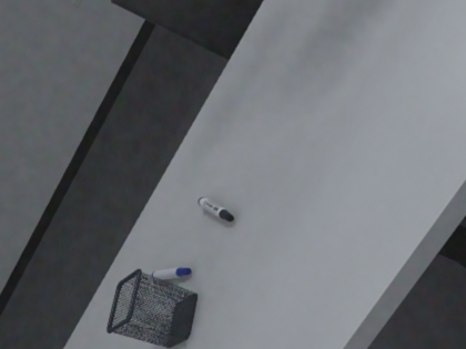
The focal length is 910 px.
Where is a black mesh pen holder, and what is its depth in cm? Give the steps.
Pixel: (181, 325)
Edge pixels: (114, 298), (194, 318)
Apparent size = sqrt((194 - 114)**2 + (318 - 298)**2) = 82 px
Physical size ~ 12.0 cm
Depth = focal length * physical size / apparent size = 910 * 12.0 / 82 = 133.2 cm
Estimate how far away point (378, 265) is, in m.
0.904
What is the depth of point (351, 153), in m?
1.038
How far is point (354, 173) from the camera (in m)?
1.014
